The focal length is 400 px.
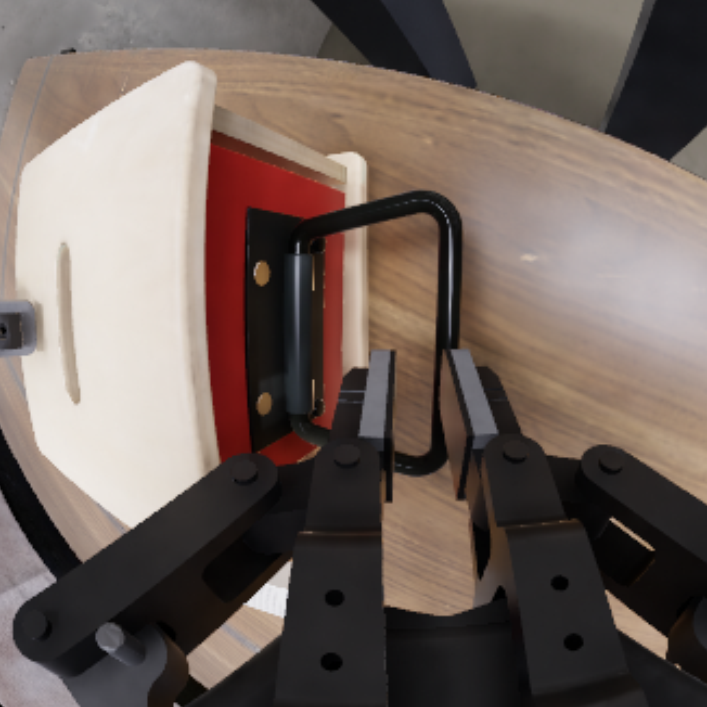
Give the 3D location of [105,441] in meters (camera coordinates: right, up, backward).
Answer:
(-0.087, -0.034, -0.120)

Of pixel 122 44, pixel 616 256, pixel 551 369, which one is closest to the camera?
pixel 616 256

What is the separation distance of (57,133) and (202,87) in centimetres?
44.4

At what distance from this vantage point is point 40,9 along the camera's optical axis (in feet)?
1.22

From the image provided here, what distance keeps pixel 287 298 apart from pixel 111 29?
89.5 cm

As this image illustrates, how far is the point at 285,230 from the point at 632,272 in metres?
0.14

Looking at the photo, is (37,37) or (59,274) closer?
(59,274)

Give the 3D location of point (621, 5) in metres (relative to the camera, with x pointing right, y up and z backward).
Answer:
(0.746, 0.951, -0.606)

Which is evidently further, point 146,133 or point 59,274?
point 59,274

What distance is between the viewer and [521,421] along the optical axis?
0.544 feet

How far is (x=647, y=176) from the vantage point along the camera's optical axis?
120 millimetres

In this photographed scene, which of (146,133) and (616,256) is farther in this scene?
(616,256)

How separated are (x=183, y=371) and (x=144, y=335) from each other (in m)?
0.02

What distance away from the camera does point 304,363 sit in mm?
140

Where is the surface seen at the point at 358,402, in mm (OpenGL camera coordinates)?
(1, -12, -95)

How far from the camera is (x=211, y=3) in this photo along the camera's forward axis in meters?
0.66

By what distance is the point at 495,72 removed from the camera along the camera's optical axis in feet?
2.73

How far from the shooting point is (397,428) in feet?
0.63

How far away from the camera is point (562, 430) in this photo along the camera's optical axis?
0.519 ft

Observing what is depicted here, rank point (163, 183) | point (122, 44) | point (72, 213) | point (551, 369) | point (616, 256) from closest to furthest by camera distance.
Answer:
point (163, 183)
point (72, 213)
point (616, 256)
point (551, 369)
point (122, 44)

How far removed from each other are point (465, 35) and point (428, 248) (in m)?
1.12

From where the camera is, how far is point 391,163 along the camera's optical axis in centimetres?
16.9

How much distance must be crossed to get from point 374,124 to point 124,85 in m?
0.27
